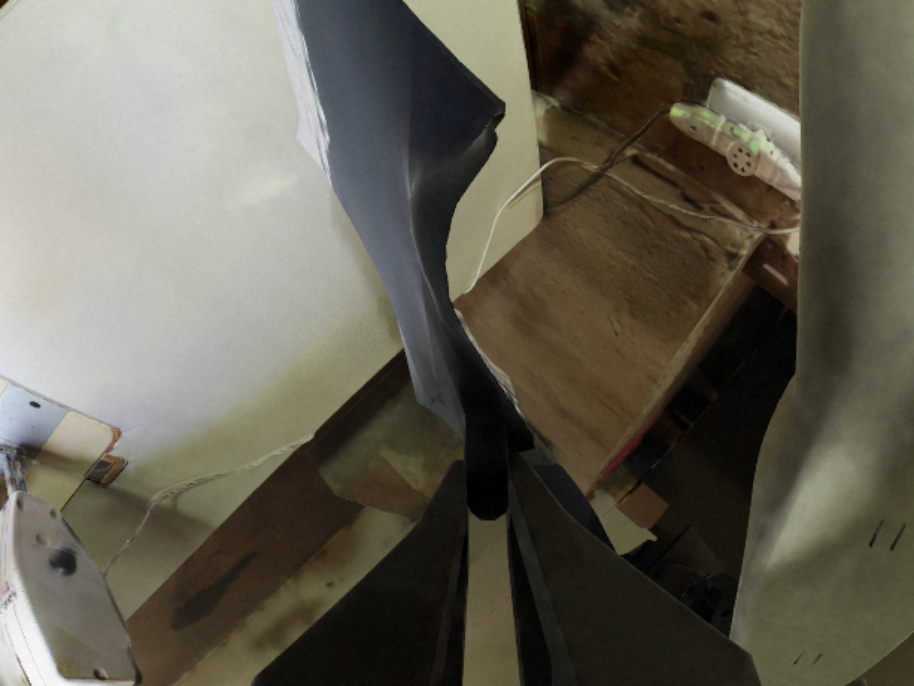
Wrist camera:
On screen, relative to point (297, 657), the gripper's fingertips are higher.
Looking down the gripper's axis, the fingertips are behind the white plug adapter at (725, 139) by 31.9 cm.
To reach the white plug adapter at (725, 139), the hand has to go right.
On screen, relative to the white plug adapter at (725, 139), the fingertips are lower.
